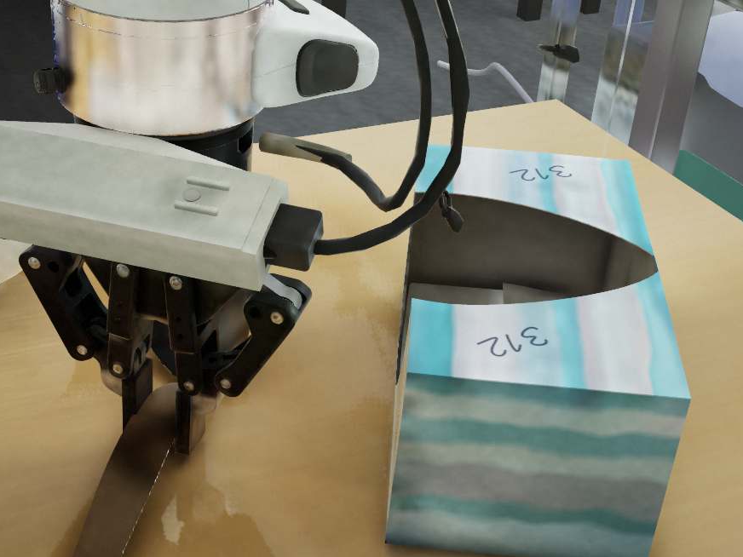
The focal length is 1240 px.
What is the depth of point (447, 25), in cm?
39.9
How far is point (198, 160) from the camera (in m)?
0.451
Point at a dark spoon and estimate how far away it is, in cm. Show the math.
Location: (101, 525)
Edge pixels: (103, 473), (149, 494)
Size in pixels = √((149 - 103)² + (494 - 473)²) = 51 px
Actual size ≈ 2.4 cm
Depth = focal length · actual size / size in pixels = 1240 · 2.4 / 51 = 58.4 cm
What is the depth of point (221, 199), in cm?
43.4
